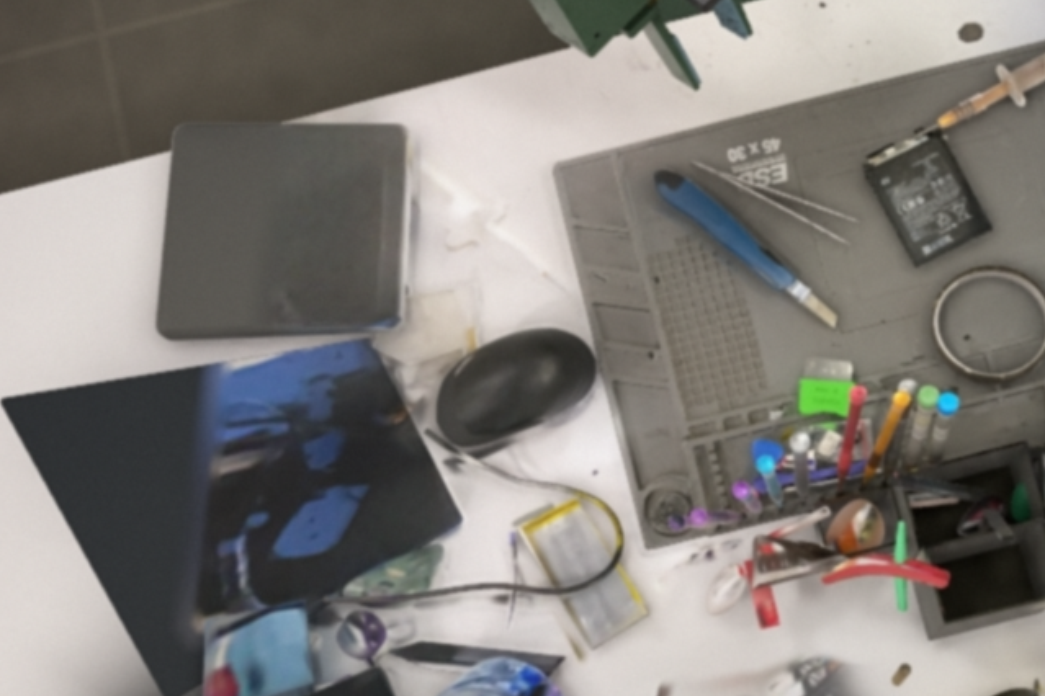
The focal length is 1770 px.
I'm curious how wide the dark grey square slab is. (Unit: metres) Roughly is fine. 0.2 meters
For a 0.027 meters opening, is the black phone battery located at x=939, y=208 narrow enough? No
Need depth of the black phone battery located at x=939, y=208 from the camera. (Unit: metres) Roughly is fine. 1.3 meters
